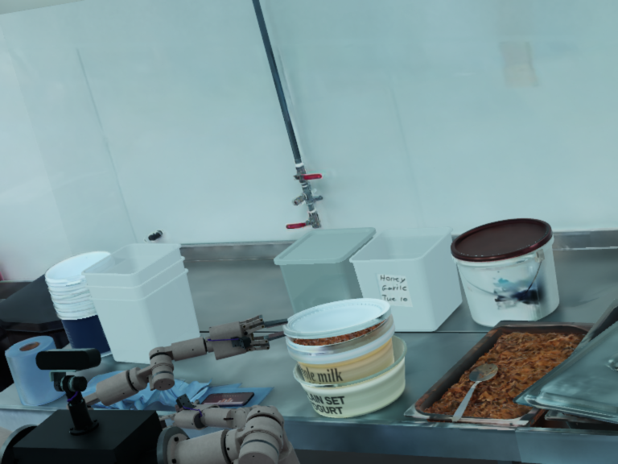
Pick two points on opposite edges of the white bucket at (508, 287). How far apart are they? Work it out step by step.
Physical span ≈ 25.6 cm
Opposite edges: (465, 293), (555, 275)
Span in pixels = sqrt((555 - 465)^2 + (293 - 275)^2) = 92 px
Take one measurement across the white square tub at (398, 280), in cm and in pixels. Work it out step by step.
Physical span ≈ 29.5 cm
Opposite edges: (359, 287), (457, 274)
Span in pixels = sqrt((457 - 359)^2 + (287 - 274)^2) = 99 px
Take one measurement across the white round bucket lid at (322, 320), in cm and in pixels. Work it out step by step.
Physical span ≈ 28.2 cm
Opposite edges: (283, 329), (390, 307)
Span in pixels = sqrt((390 - 283)^2 + (329 - 307)^2) = 109 px
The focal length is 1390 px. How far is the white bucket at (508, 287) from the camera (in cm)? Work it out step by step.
Distance = focal length * physical span / span in pixels = 1390 * 25.6 / 92 = 386.8 cm
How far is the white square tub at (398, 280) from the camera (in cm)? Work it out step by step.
Distance = focal length * physical span / span in pixels = 1390 * 29.5 / 99 = 414.2 cm
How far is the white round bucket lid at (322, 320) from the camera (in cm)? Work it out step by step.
Distance = focal length * physical span / span in pixels = 1390 * 28.2 / 109 = 359.6 cm
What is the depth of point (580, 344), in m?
3.362
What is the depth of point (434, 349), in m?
3.845
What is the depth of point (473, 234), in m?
4.007
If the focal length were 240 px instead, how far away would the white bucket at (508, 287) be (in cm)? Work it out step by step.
Distance = focal length * physical span / span in pixels = 240 * 25.6 / 92 = 66.8 cm
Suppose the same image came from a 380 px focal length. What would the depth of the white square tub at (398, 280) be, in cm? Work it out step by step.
Distance = focal length * physical span / span in pixels = 380 * 29.5 / 99 = 113.2 cm
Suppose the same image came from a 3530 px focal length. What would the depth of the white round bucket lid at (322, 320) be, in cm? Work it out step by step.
Distance = focal length * physical span / span in pixels = 3530 * 28.2 / 109 = 913.3 cm
